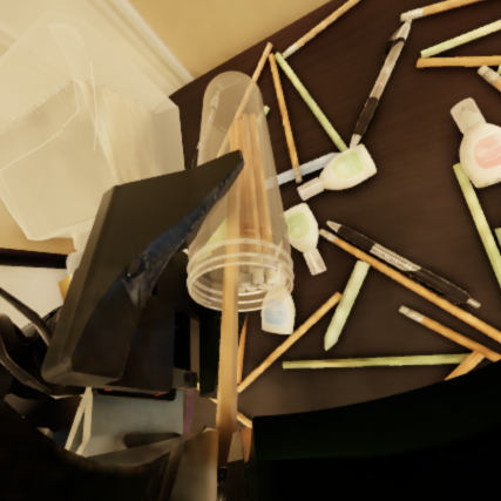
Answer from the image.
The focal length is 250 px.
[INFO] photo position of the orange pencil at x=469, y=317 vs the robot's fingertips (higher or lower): higher
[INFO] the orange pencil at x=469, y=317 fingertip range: 23.9cm
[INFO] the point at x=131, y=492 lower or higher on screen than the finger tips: lower
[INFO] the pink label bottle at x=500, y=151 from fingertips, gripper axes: 21.7cm right; 11.7cm up; 14.6cm forward
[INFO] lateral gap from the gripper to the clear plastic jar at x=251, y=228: 0.9cm right
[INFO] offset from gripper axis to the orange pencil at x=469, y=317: 19.9cm right; 2.1cm down
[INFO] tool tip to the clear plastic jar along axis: 4.4cm
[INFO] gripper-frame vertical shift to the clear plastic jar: 6.2cm up
